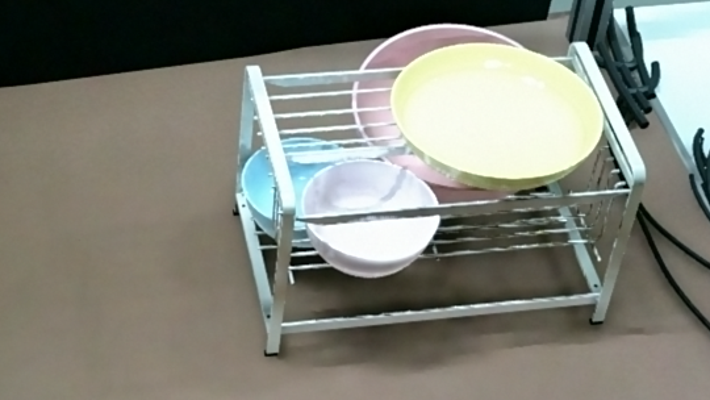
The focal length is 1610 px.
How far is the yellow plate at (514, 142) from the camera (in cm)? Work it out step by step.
Actual span ≈ 18.2 cm
Edge pixels: (391, 106), (602, 127)
Apparent span = sqrt((602 - 391)^2 + (127 - 106)^2) = 212 px
Distance = focal length * actual span / apparent span = 1610 * 18.2 / 212 = 138.2 cm
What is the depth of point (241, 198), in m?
1.533
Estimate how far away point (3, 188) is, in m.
1.565
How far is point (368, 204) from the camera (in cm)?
143.7
